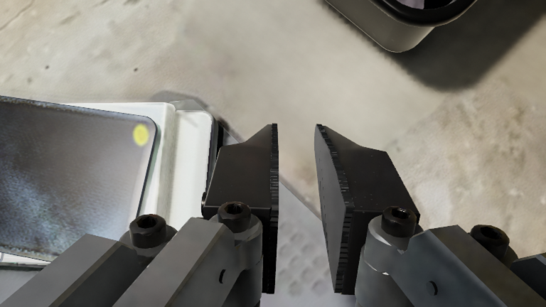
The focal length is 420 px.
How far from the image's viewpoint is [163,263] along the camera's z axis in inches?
1.92

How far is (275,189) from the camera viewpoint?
8.1 centimetres

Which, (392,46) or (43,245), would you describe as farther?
(392,46)

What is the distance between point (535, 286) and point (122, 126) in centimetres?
18.5

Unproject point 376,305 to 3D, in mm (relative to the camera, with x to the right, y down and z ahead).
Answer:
(18, 26, 72)

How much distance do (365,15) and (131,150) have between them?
0.13 metres

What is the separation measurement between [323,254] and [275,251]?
0.13 meters

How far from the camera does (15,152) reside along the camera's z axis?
0.20 metres

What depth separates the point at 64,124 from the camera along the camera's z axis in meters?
0.21

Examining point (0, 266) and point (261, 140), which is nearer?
point (261, 140)

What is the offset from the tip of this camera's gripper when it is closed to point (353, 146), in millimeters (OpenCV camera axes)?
(13, 5, -31)

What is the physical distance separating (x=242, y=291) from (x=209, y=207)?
16 millimetres

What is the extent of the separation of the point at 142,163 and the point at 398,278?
6.13 inches

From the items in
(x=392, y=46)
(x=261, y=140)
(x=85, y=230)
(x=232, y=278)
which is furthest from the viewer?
(x=392, y=46)

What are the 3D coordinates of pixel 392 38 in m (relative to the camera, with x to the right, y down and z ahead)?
(0.058, -0.055, 0.204)

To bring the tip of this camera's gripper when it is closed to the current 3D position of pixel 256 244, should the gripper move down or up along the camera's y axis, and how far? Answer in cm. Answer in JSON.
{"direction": "down", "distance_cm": 2.1}

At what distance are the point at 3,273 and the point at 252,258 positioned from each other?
206 mm

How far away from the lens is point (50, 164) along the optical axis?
7.93 inches

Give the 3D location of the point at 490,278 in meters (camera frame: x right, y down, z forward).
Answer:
(0.025, 0.014, 0.048)

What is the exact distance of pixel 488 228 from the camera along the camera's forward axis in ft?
0.21

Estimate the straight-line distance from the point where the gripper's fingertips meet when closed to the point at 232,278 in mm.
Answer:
77

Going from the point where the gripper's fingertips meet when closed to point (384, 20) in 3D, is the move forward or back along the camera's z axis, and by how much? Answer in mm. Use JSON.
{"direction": "forward", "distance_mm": 57}

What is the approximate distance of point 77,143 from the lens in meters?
0.20

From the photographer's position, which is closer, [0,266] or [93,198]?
[93,198]

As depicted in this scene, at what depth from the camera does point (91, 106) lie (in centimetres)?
21.2

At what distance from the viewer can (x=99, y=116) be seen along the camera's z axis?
20.5 centimetres

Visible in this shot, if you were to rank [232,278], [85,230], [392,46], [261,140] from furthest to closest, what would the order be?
[392,46], [85,230], [261,140], [232,278]
